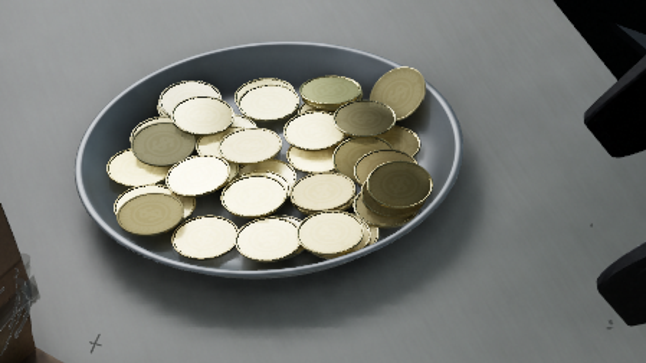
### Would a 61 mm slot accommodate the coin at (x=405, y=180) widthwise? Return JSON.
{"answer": true}

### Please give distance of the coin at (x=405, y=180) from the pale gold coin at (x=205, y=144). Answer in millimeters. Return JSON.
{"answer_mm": 115}

